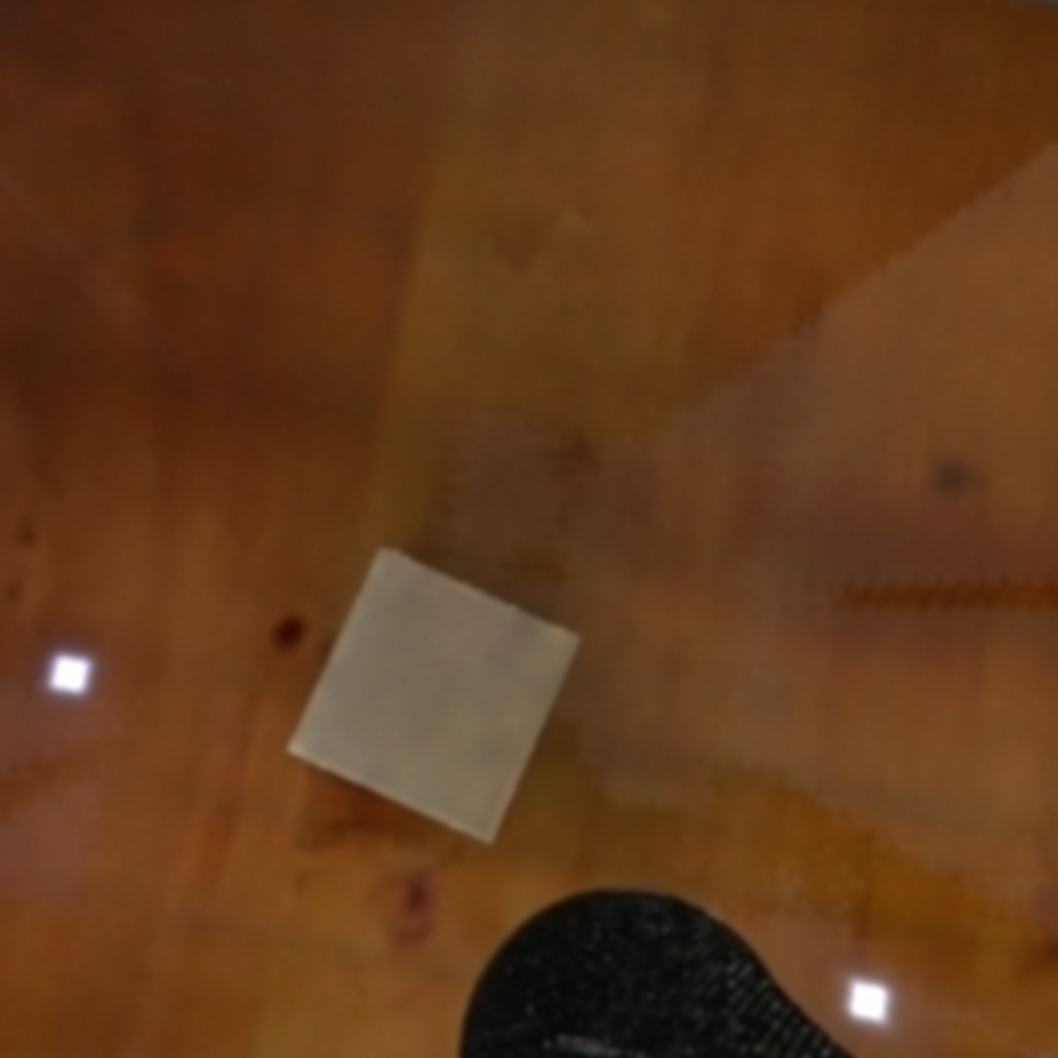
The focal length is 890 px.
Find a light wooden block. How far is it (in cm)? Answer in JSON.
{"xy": [426, 738], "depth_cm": 23.0}
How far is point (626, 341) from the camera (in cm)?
30.4
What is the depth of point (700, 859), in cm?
29.3
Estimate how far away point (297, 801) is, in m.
0.290
